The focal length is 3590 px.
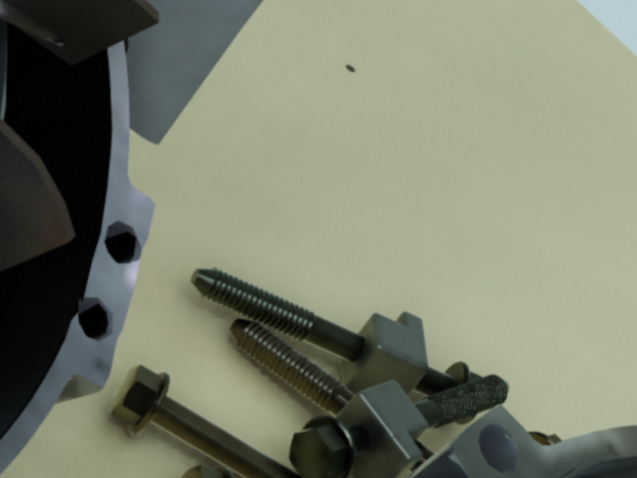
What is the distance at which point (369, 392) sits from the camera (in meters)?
0.522

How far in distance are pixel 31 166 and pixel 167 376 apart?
134 mm

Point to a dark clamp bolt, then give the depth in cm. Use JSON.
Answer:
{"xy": [382, 428], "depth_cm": 51.9}

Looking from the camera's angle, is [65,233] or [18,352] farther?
[18,352]

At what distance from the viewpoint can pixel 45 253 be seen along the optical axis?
17.09 inches

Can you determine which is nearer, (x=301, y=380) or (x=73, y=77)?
(x=73, y=77)

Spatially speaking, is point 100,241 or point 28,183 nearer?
point 28,183

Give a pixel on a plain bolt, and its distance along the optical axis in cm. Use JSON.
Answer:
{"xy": [145, 394], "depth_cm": 50.7}

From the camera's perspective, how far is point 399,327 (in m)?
0.553

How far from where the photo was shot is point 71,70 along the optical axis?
1.442 ft

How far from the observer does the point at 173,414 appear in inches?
20.07

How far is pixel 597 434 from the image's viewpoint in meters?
0.409

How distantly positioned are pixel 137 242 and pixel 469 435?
57 mm

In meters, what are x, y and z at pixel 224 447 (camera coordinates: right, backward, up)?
(-0.013, -0.512, -0.030)

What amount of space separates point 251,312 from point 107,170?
0.380ft

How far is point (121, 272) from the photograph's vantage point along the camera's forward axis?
0.427 metres

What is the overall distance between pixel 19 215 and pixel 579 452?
71mm

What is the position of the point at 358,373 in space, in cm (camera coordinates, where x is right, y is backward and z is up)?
(0.6, -54.8, -2.1)

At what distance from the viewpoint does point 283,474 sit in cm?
51.5
